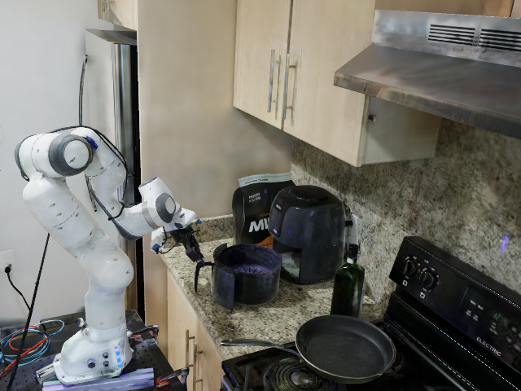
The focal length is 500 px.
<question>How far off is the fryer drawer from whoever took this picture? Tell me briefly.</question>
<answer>About 1.68 meters.</answer>
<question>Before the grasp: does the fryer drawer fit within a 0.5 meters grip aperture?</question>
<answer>Yes</answer>
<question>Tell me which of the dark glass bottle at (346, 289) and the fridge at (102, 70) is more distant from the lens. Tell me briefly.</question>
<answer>The farther one is the fridge.</answer>
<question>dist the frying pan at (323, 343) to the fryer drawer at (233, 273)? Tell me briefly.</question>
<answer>About 0.39 meters apart.</answer>
